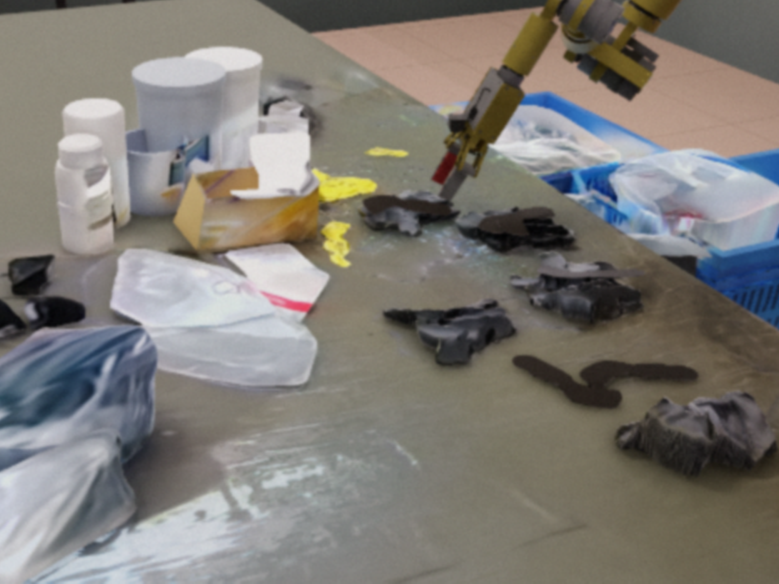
To grasp the small white bottle @ (80, 177), the gripper must open about 0.3 feet.
Relative to the camera, the translucent plastic bag @ (246, 342) sits at a depth of 4.6 feet.
Taking its longest dimension, the small white bottle @ (80, 177) measures about 0.6 feet.
